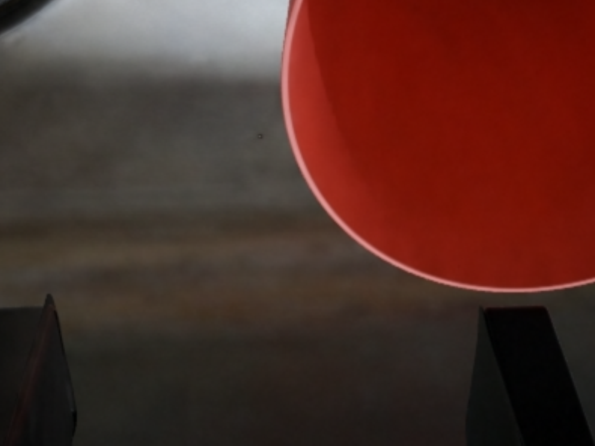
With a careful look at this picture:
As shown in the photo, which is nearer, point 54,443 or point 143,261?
point 54,443

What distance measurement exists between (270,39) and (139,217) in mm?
80

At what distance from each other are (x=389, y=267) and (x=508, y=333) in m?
0.25

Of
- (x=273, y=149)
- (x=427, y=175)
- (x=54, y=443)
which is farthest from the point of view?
(x=273, y=149)

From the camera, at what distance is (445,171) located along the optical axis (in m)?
0.19

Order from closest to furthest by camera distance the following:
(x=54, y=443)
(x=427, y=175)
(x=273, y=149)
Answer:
(x=54, y=443), (x=427, y=175), (x=273, y=149)

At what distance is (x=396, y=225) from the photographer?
17.4 centimetres

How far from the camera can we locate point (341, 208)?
161mm

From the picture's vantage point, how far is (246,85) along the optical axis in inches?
12.34

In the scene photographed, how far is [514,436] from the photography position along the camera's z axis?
0.09 meters

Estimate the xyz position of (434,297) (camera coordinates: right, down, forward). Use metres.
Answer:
(0.051, 0.027, 0.344)

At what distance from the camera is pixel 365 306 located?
1.116 feet

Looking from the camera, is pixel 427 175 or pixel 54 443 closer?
pixel 54 443

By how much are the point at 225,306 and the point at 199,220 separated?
0.03 m

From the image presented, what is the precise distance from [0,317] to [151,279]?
0.24 meters

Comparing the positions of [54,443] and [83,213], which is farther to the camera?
[83,213]

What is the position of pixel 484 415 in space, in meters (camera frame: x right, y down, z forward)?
(0.020, 0.021, 0.101)

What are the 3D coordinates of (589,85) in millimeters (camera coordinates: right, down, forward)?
(64, -30, 204)

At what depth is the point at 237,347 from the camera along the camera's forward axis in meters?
0.33

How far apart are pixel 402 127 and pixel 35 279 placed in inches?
7.05

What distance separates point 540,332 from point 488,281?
0.239ft

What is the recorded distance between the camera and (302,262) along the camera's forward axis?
1.125 feet

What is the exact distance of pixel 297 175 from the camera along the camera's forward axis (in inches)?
13.10
